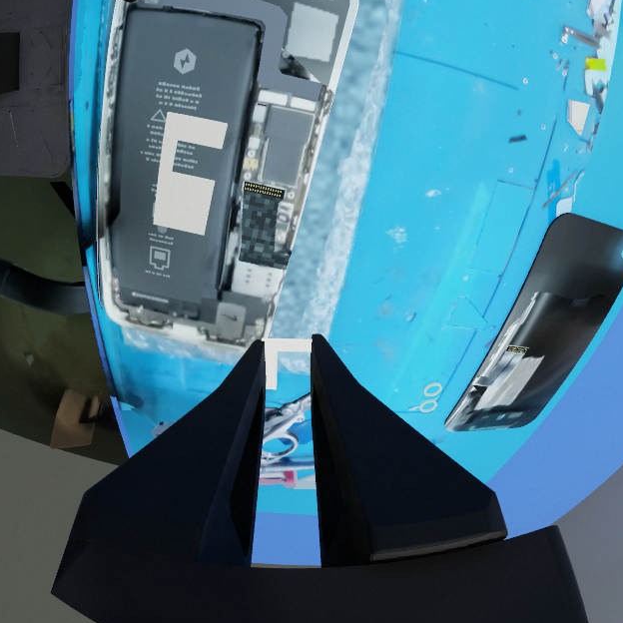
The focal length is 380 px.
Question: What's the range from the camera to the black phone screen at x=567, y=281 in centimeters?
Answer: 15.2cm.

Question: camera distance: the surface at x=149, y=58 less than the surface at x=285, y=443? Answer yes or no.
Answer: Yes.

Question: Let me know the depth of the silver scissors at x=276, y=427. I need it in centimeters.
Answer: 19.9cm.

